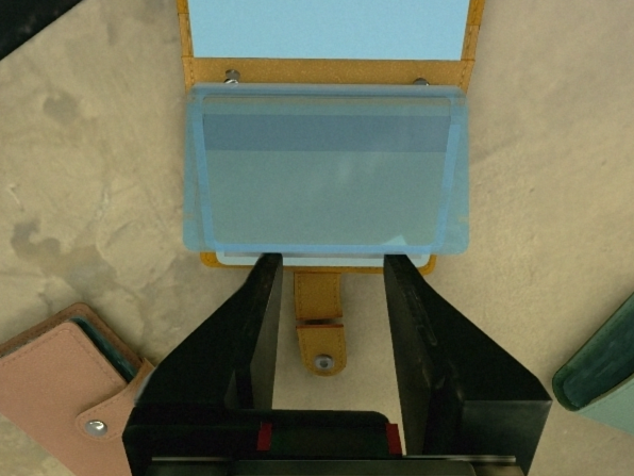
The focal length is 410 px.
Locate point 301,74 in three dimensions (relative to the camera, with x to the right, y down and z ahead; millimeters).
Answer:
(-6, -60, 150)

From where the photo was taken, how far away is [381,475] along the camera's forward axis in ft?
0.26

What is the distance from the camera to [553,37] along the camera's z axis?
14.8 cm

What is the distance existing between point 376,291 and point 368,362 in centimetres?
4.4

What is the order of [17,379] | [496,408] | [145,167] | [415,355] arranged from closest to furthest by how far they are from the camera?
[496,408] < [415,355] < [145,167] < [17,379]

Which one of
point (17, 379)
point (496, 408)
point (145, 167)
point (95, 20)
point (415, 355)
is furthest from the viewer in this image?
point (17, 379)

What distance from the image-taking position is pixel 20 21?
0.15 metres

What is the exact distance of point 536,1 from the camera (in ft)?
0.47

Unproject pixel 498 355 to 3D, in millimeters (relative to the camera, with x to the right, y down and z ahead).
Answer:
(48, 31, 109)

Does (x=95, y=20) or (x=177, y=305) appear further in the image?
(x=177, y=305)

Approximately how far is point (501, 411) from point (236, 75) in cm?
13.2

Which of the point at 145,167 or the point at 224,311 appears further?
the point at 145,167

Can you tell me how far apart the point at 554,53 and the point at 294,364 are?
17.8 cm

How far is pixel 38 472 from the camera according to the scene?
25.5 centimetres

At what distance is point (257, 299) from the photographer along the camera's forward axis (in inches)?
5.21

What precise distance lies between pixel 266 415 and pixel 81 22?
0.15m

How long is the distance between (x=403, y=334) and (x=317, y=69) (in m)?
0.10

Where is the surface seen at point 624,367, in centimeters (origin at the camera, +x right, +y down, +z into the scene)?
(14.2, 6.0, 19.1)

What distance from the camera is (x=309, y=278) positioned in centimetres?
18.9

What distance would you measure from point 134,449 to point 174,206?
0.11 meters

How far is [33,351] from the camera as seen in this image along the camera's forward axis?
0.18 m

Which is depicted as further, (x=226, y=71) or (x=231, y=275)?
(x=231, y=275)

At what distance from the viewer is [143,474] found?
0.10 meters
